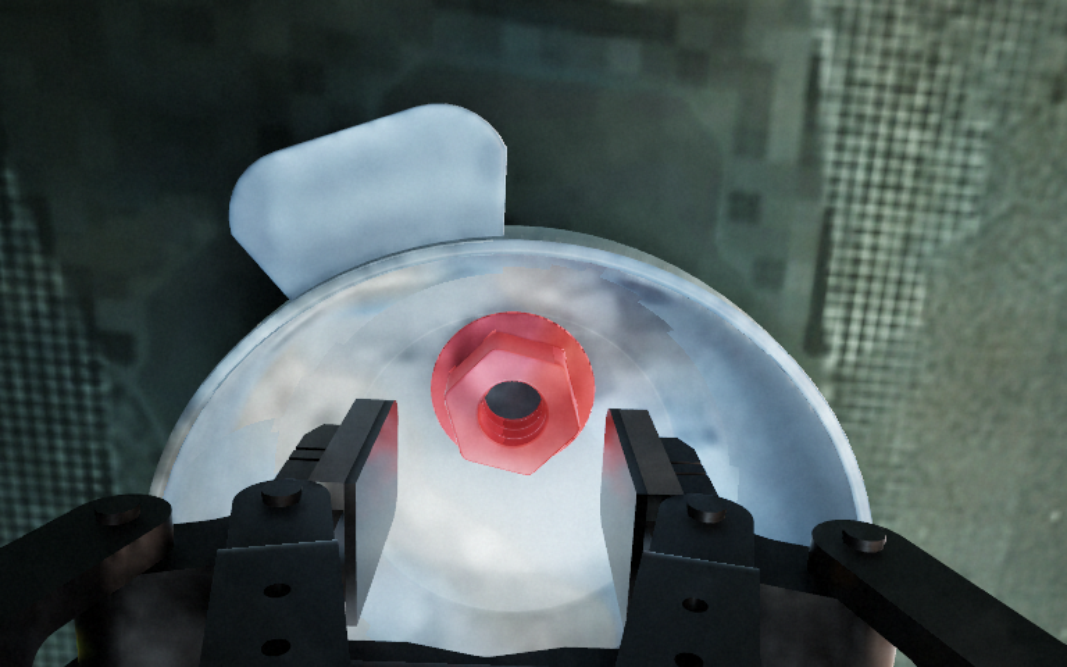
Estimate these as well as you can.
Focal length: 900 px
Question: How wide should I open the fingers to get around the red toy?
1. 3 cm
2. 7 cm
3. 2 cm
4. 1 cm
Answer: 1

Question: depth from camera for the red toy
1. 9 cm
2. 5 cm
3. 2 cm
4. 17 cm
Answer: 4

